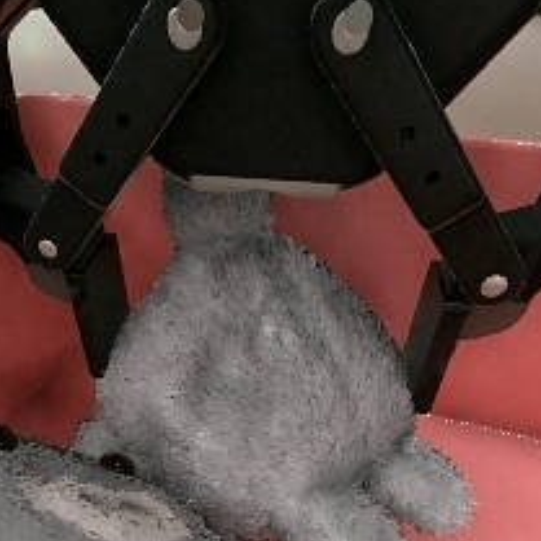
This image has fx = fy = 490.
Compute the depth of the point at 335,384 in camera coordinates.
11.5cm
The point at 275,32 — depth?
9.3cm
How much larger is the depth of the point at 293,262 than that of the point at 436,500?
2.4cm
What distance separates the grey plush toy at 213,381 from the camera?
11.5cm
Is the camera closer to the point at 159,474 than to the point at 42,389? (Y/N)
Y
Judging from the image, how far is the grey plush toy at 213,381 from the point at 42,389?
11.4cm
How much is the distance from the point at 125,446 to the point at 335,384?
5.9cm
